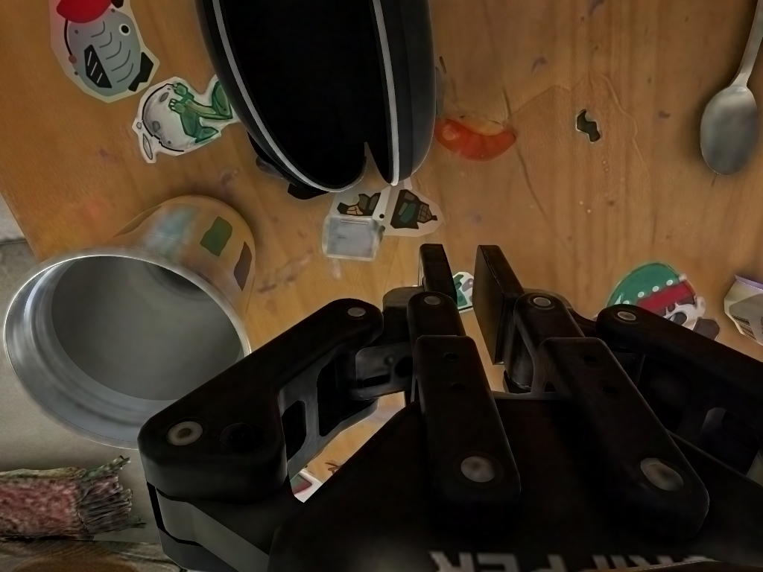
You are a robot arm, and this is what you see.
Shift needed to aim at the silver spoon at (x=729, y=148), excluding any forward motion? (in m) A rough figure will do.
right by 0.18 m; up by 0.01 m
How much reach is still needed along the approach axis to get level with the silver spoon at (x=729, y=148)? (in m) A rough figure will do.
0.15 m
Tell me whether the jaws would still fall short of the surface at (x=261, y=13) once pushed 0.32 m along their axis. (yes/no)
no
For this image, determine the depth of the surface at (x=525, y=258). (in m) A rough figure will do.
0.34 m
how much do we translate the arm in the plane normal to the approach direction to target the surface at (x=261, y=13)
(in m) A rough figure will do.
left by 0.08 m; up by 0.08 m
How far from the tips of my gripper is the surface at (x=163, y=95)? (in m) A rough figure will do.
0.20 m
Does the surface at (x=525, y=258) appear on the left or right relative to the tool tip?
right
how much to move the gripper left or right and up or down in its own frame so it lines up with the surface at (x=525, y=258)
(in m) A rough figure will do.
right by 0.07 m; down by 0.06 m
